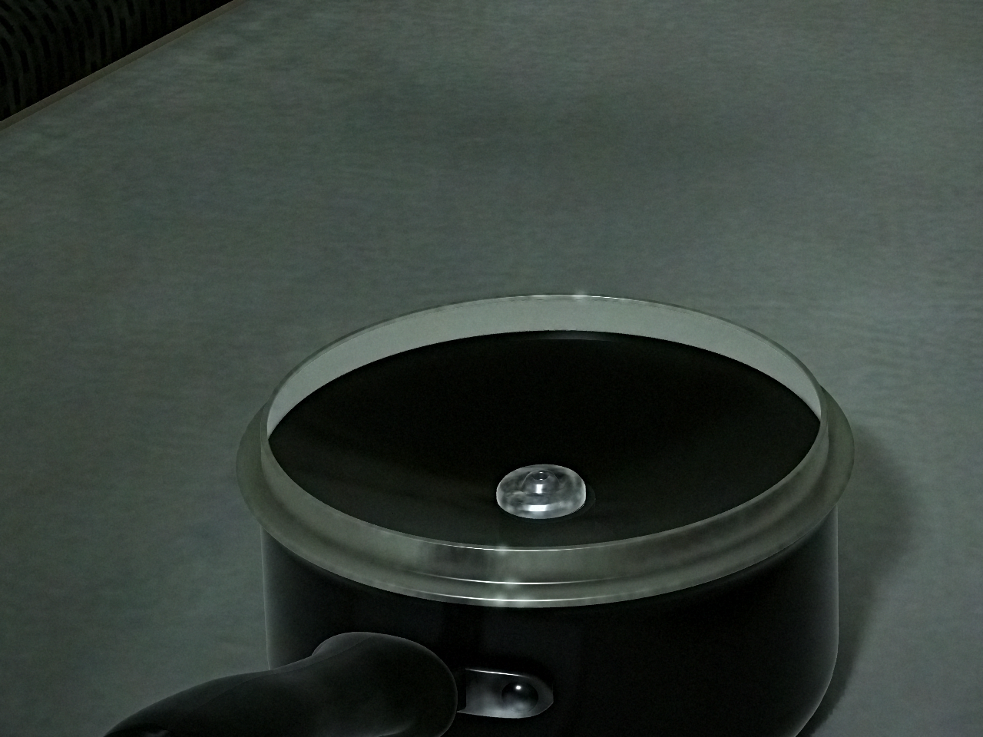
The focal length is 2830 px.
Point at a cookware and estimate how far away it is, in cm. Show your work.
Location: (601, 426)
Endpoints: (236, 459), (853, 440)
Span in pixels = √((853 − 236)² + (459 − 440)²) = 617 px
Real span ≈ 15.1 cm
Distance from the camera = focal length × real span ÷ span in pixels = 2830 × 15.1 ÷ 617 = 69.3 cm
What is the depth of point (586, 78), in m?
1.136
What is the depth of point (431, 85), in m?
1.135
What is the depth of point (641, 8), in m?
1.212
